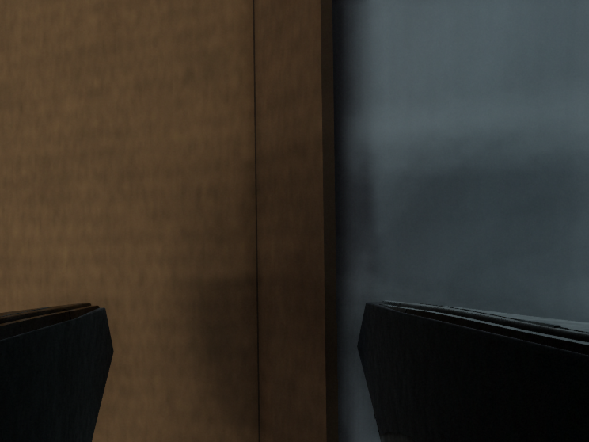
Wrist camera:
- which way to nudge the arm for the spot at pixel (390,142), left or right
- right
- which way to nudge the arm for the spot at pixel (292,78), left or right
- right
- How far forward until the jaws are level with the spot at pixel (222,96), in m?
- 0.05 m
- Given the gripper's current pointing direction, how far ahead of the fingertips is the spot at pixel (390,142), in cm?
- 3 cm
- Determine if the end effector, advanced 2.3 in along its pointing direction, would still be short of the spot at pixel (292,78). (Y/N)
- N
